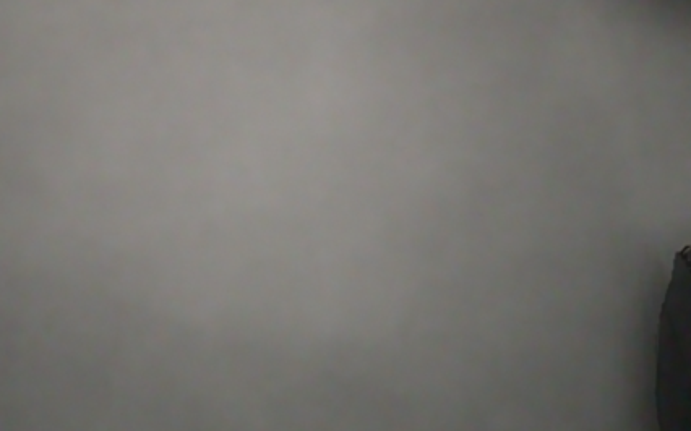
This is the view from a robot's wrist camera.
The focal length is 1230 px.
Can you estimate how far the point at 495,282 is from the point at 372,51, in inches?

1.0 inches.

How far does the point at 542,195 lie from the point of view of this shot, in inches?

4.8 inches.

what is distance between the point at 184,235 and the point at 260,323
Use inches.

0.4 inches.

